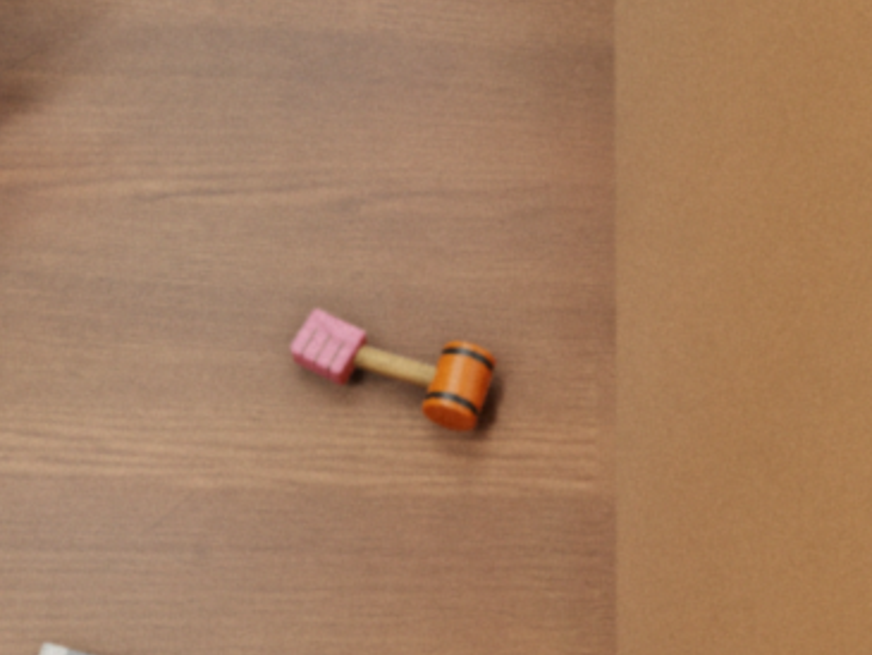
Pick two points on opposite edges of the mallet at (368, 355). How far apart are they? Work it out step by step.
Physical span: about 10.1 cm
Endpoints: (298, 332), (484, 394)
Span in pixels = sqrt((484 - 298)^2 + (394 - 332)^2) = 196 px
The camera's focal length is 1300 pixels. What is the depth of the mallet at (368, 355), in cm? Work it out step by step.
Depth = focal length * physical span / span in pixels = 1300 * 10.1 / 196 = 67.0 cm
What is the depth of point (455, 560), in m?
0.649
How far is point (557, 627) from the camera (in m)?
0.640
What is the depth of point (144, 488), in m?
0.654
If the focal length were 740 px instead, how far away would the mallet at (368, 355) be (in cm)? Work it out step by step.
Depth = focal length * physical span / span in pixels = 740 * 10.1 / 196 = 38.1 cm
